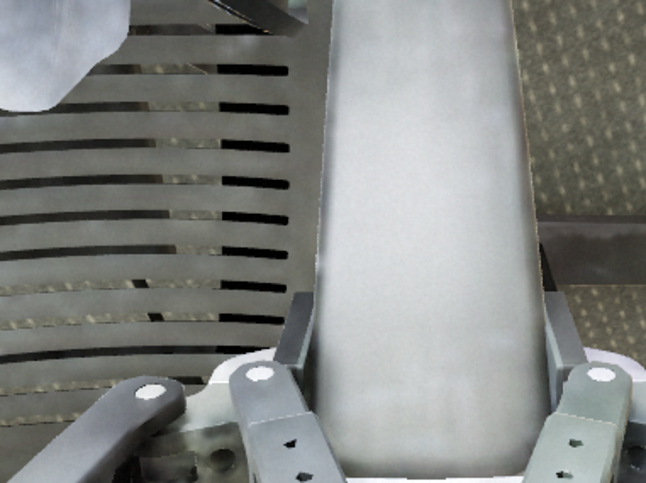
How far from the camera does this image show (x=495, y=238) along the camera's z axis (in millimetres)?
187

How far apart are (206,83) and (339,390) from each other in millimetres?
422

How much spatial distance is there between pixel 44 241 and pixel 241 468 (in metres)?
0.506

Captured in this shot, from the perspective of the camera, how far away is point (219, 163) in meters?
0.584

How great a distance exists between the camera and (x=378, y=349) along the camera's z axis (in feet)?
0.578

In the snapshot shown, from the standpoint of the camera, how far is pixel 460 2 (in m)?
0.230

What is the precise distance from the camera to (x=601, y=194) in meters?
1.053

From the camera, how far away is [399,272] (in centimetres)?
18.5

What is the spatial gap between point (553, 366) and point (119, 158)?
1.584ft

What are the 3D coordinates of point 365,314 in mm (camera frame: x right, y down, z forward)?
(9, 16, 181)

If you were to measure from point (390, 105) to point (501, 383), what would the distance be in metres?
0.077

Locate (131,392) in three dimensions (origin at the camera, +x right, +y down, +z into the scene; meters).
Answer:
(-0.034, 0.027, 0.156)

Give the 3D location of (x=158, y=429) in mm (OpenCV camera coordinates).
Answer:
(-28, 33, 151)

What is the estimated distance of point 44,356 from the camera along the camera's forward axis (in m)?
0.681

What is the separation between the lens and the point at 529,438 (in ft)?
0.541

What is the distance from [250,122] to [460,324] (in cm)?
40.7

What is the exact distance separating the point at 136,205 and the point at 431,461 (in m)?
0.478

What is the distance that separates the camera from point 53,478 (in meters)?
0.134
